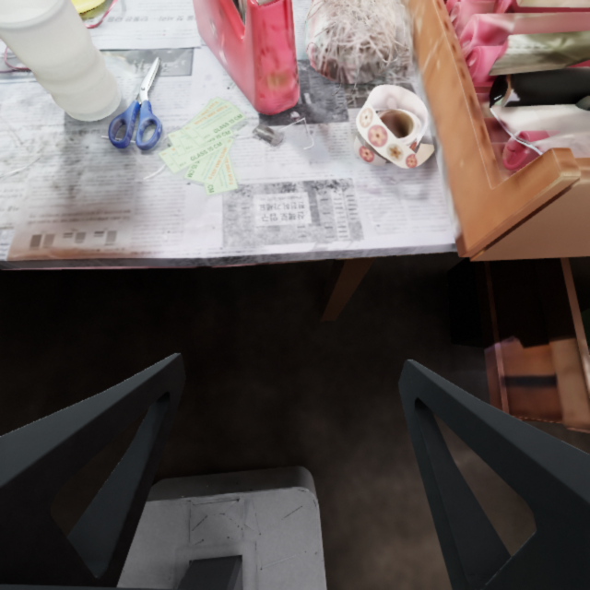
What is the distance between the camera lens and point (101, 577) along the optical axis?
7.1cm

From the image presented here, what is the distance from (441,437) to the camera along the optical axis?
3.73 inches

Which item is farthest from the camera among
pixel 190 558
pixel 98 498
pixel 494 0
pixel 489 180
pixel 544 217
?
pixel 190 558

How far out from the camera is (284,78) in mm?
325

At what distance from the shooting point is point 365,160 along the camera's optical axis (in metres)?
0.331

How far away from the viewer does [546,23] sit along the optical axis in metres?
0.293

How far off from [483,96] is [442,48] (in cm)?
7.0

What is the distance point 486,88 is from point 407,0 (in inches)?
7.73

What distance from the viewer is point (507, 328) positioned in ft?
2.264

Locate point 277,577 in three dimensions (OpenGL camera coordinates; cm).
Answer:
(-3.9, -64.3, -63.5)

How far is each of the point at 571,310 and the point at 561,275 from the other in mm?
71

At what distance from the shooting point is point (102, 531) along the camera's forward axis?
78 mm

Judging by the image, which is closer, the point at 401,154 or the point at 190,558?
the point at 401,154

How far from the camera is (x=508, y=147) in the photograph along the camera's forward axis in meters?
0.274

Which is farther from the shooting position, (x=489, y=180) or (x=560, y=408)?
(x=560, y=408)

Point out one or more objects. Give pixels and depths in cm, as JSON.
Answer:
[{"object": "brown crate", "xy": [489, 229], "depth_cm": 24.3}, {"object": "black cylinder", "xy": [566, 78], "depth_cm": 28.0}, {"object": "red tape dispenser", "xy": [241, 47], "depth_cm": 31.6}, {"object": "sticker roll", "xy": [396, 106], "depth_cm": 34.8}]

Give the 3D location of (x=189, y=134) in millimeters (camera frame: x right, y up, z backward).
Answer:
(-127, 194, -337)

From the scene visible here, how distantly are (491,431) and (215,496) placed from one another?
0.808 meters
